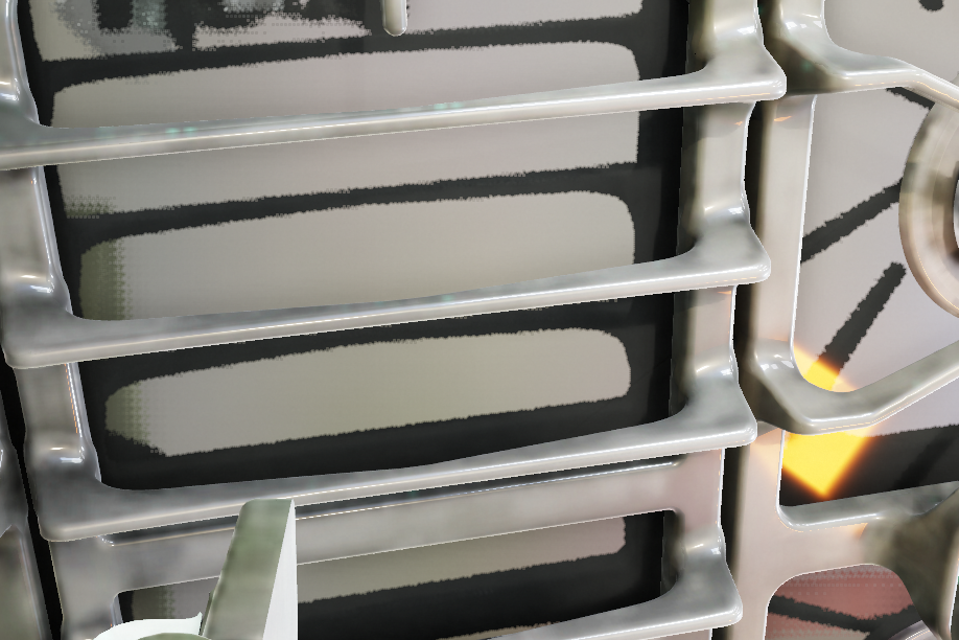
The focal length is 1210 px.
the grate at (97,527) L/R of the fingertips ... left
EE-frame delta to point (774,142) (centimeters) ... right by 8.2, up by 2.8 and forward by 18.8
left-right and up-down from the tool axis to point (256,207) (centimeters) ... left by 6.6 and up by 1.0
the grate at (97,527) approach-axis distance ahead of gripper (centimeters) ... 13.9
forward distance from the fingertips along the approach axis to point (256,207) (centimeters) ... 19.1
